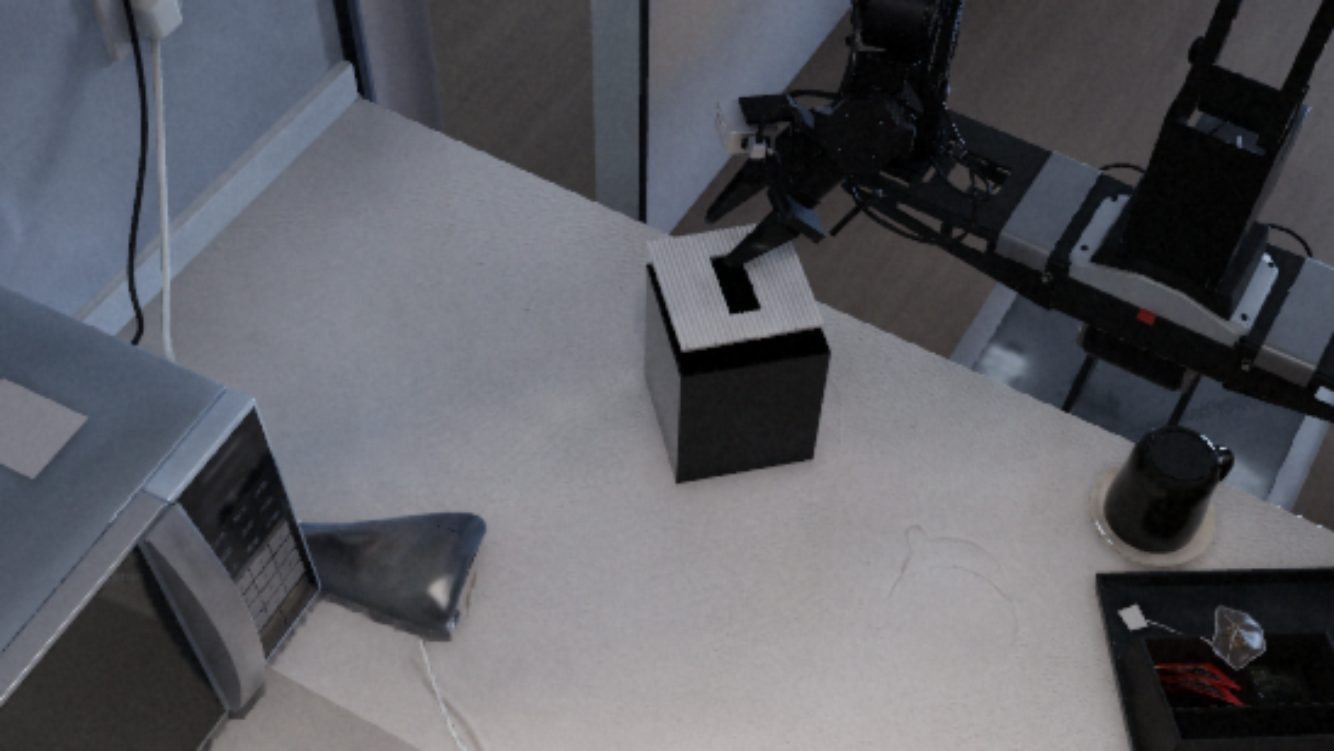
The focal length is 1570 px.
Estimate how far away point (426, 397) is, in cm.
146.4
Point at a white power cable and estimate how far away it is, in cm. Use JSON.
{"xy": [156, 20], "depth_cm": 130.5}
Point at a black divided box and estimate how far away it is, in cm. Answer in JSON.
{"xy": [1274, 740], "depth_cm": 122.1}
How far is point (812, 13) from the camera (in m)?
2.900
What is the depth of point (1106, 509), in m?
1.420
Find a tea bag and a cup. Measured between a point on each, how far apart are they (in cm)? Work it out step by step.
Tea bag: at (1238, 633), depth ≈ 127.8 cm
Cup: at (1186, 477), depth ≈ 134.2 cm
Gap in the image plane ≈ 13.3 cm
Depth gap = 134.2 - 127.8 = 6.4 cm
Distance = √(gap in the image plane² + depth gap²) = √(13.3² + 6.4²) = 14.8 cm
